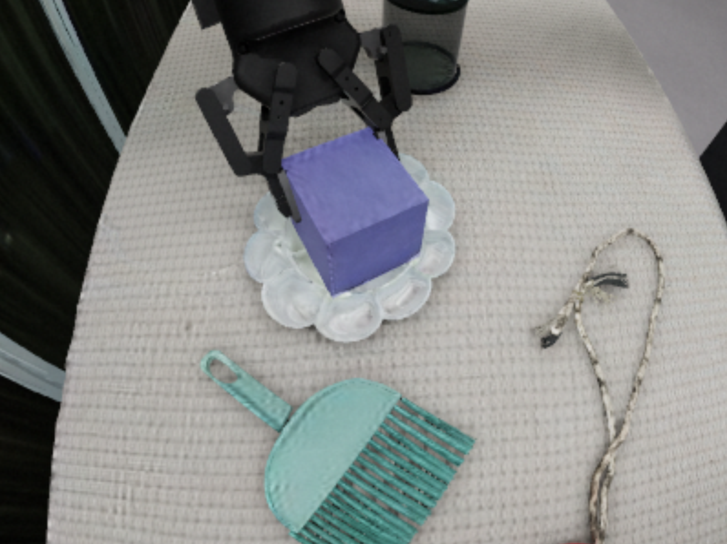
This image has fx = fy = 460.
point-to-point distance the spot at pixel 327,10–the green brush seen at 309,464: 276 mm
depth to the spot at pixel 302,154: 287 mm
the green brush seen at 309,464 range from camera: 278 mm
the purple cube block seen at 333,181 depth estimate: 276 mm
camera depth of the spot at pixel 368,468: 279 mm
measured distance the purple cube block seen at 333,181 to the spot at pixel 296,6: 107 mm
